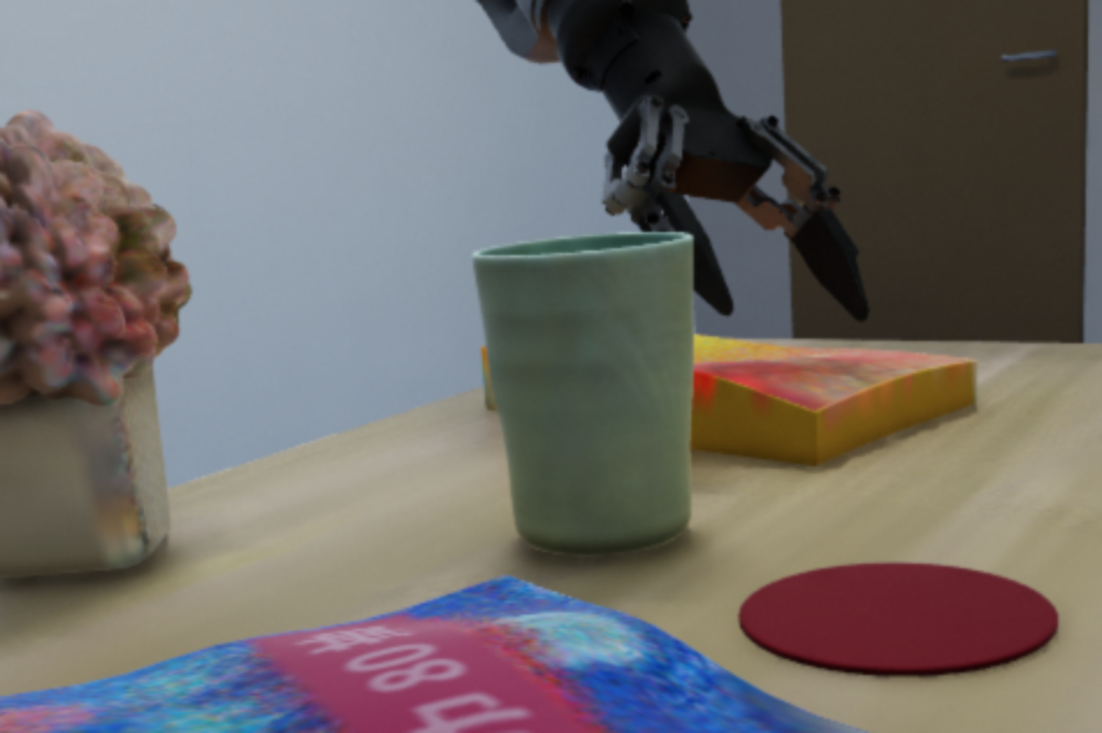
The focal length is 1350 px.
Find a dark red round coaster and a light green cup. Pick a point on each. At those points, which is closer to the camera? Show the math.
Dark red round coaster: at (792, 622), depth ≈ 39.9 cm
Light green cup: at (609, 388), depth ≈ 46.2 cm
Depths: 39.9 < 46.2
Closer: dark red round coaster
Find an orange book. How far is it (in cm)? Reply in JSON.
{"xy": [810, 395], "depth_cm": 59.8}
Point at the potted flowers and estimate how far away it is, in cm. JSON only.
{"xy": [8, 270], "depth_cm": 45.8}
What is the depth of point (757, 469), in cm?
59.0
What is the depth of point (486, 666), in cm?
30.4
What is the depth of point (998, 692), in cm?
34.7
